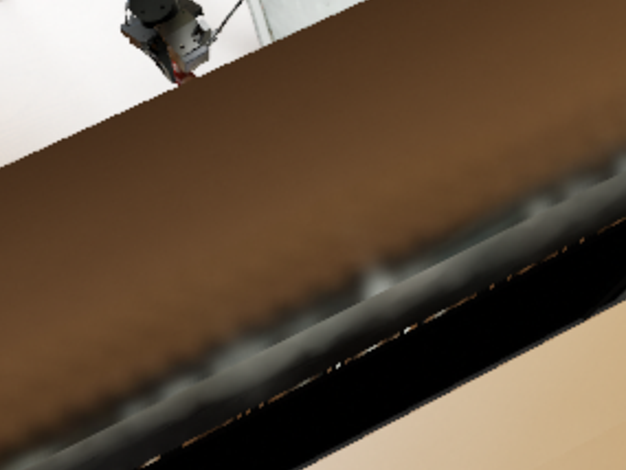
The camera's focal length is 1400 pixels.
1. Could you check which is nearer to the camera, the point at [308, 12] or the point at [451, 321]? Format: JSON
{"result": "point at [451, 321]"}
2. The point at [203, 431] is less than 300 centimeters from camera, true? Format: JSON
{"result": true}
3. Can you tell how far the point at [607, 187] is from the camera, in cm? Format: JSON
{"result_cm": 189}
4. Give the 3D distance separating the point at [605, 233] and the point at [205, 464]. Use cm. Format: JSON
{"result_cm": 66}
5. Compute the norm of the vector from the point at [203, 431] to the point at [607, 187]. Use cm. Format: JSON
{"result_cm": 63}
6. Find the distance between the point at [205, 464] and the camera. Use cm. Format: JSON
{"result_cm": 205}
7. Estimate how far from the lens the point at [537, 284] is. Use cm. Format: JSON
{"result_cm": 202}
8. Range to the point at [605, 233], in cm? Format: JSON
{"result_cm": 190}
